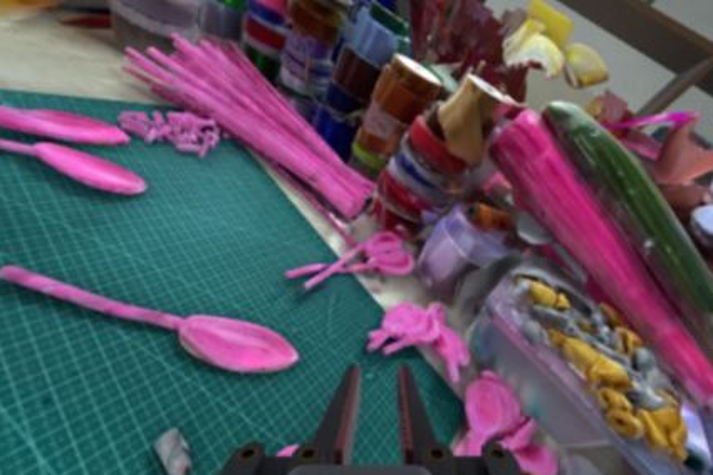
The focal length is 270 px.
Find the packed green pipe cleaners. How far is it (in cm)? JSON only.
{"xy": [596, 161], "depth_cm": 26.4}
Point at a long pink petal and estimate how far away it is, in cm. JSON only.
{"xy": [234, 353], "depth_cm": 17.7}
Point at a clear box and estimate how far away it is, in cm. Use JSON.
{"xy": [512, 358], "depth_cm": 26.4}
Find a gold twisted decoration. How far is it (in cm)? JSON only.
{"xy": [582, 361], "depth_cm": 21.9}
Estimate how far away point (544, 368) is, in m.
0.203
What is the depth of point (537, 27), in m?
0.308
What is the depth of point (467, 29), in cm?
41.5
